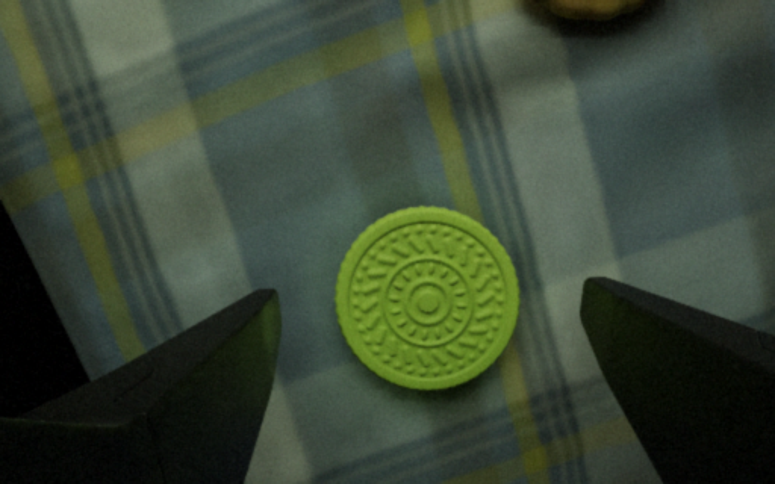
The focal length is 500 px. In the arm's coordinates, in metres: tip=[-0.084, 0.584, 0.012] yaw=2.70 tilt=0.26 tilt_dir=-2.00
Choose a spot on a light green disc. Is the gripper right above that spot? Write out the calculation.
Light green disc: at (441, 328)
Spot straight below the gripper: (428, 298)
Offset right in the image ≈ 0.004 m
Offset up in the image ≈ -0.008 m
Image right, in the arm's axes = (cos(yaw), sin(yaw)) = (cos(2.70), sin(2.70)) = (-0.904, 0.427)
Image up, in the arm's axes = (-sin(yaw), cos(yaw)) = (-0.427, -0.904)
Move = offset right * image right + offset up * image up = 0.004 * (-0.904, 0.427) + (-0.008) * (-0.427, -0.904) = (0.000, 0.009) m
New position = tip + move = (-0.084, 0.584) + (0.000, 0.009) = (-0.084, 0.593) m
Length of the move = sqrt(0.000^2 + 0.009^2) = 0.009 m
Lined up (within 0.02 m)? 0.009 < 0.02, so yes
